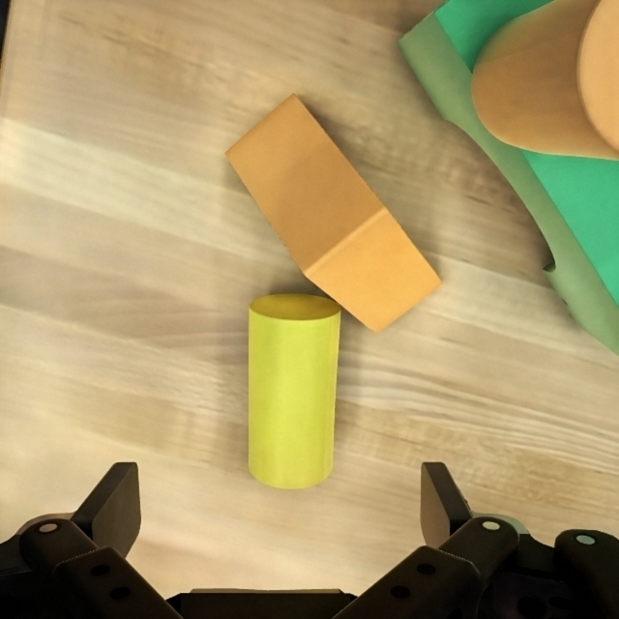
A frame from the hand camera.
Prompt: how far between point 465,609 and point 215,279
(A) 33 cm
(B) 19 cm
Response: (B) 19 cm

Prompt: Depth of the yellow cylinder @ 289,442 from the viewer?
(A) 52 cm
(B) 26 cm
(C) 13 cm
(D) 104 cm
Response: (B) 26 cm

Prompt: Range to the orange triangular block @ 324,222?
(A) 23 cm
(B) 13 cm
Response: (A) 23 cm

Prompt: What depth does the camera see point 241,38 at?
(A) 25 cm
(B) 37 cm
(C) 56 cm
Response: (A) 25 cm

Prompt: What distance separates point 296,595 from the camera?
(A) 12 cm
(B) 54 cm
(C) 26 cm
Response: (A) 12 cm

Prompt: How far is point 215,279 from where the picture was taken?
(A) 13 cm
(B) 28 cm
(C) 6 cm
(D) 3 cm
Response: (B) 28 cm

